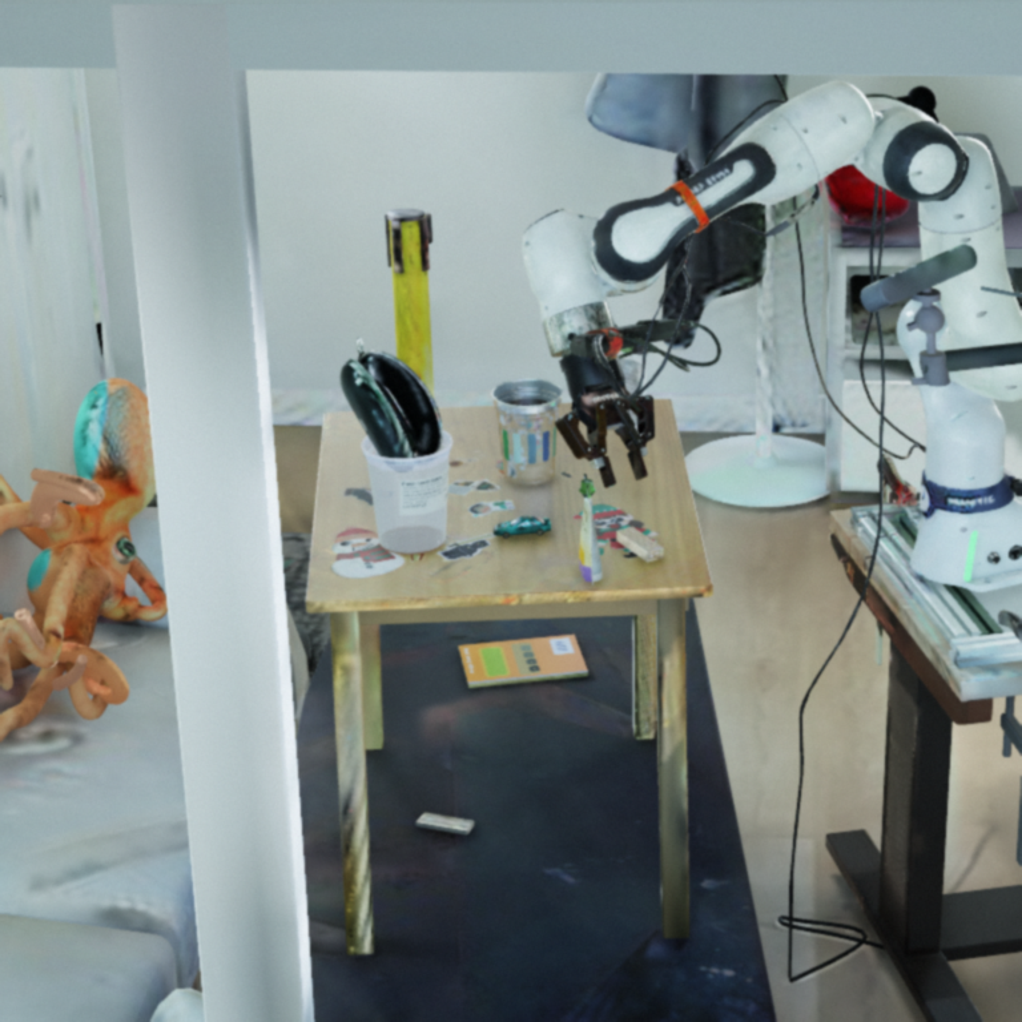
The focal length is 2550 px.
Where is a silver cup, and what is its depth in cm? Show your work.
Position in the image: (534, 465)
Opposite edges: (526, 377), (526, 485)
Apparent size = 485 − 377 = 108 px
Physical size ≈ 14.9 cm
Distance = focal length × physical size ÷ apparent size = 2550 × 14.9 ÷ 108 = 351.8 cm
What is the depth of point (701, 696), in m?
3.992
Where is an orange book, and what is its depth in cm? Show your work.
Position in the image: (531, 667)
Opposite edges: (463, 666), (581, 655)
Apparent size = √((581 − 463)² + (666 − 655)²) = 119 px
Physical size ≈ 19.2 cm
Distance = focal length × physical size ÷ apparent size = 2550 × 19.2 ÷ 119 = 411.4 cm
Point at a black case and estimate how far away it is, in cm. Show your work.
Position in the image: (403, 418)
Opposite edges: (358, 418), (422, 380)
Apparent size = √((422 − 358)² + (418 − 380)²) = 74 px
Physical size ≈ 9.7 cm
Distance = focal length × physical size ÷ apparent size = 2550 × 9.7 ÷ 74 = 334.3 cm
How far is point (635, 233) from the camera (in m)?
3.166
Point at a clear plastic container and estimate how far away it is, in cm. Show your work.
Position in the image: (418, 493)
Opposite edges: (372, 497), (448, 490)
Apparent size = √((448 − 372)² + (497 − 490)²) = 76 px
Physical size ≈ 9.7 cm
Distance = focal length × physical size ÷ apparent size = 2550 × 9.7 ÷ 76 = 325.5 cm
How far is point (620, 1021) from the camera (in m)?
3.238
